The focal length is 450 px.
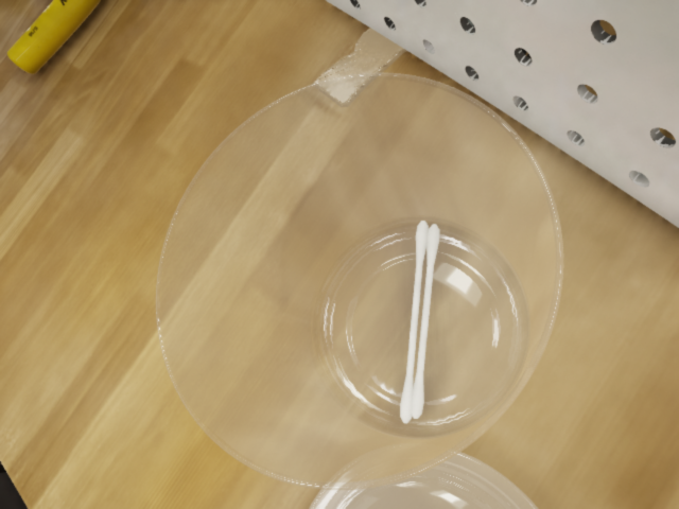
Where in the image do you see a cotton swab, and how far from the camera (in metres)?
(404, 406), 0.156 metres

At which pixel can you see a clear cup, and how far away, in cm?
[319,264], 17.6 cm

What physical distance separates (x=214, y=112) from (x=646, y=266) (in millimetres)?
218

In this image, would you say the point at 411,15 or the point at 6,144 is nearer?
the point at 411,15

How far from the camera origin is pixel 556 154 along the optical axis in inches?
7.03

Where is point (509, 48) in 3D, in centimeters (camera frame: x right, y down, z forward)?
(5.8, -7.0, 15.3)

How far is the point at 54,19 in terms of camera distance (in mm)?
311

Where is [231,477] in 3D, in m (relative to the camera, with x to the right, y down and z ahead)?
(-0.045, 0.092, 0.186)

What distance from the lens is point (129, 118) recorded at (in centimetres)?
27.8

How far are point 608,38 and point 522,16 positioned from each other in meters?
0.03

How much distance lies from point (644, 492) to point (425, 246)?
102 millimetres

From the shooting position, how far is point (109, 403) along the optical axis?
219mm

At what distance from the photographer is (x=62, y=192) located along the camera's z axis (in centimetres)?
28.0

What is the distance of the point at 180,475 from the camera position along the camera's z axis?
19.4 centimetres

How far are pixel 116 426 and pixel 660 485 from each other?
0.22 meters

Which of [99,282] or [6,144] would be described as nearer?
[99,282]

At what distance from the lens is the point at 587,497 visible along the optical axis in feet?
0.47

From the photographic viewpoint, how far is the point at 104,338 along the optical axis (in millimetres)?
232

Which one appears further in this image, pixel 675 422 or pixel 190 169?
pixel 190 169
